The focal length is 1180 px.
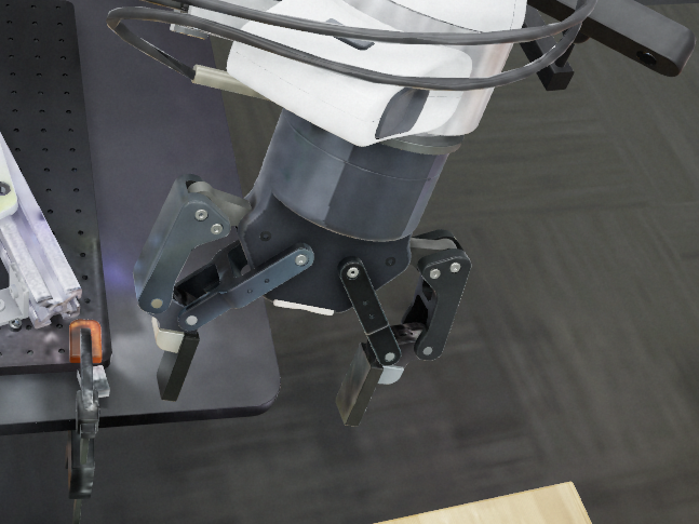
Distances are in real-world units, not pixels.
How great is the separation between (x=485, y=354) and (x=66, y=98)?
107.6 cm

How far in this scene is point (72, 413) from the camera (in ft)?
3.25

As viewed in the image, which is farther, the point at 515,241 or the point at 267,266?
the point at 515,241

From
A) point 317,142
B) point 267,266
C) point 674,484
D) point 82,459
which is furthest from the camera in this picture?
point 674,484

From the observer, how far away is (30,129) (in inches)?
45.03

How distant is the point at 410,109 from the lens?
1.477 feet

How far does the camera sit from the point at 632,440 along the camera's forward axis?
2.02 meters

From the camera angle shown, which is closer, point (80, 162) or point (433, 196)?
point (80, 162)

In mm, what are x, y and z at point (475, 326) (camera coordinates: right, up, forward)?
(225, -115, 2099)

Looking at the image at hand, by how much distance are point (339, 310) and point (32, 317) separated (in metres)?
0.52

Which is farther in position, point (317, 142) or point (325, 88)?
point (317, 142)

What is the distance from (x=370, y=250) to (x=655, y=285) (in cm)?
181.3

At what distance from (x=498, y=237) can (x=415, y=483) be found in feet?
1.89

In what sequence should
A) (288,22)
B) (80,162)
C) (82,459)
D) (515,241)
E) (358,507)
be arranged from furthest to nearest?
(515,241) → (358,507) → (80,162) → (82,459) → (288,22)

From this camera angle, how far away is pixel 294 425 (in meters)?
1.90

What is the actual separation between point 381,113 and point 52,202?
0.72 meters

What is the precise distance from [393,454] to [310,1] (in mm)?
1498

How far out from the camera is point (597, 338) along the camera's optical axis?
214.2cm

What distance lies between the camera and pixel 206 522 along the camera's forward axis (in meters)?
1.76

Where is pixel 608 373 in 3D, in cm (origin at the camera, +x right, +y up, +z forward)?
(46.1, -19.8, 209.7)

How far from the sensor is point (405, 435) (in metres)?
1.93

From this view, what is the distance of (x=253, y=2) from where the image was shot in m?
0.54

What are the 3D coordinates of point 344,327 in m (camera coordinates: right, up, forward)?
(-0.009, -0.113, 2.036)
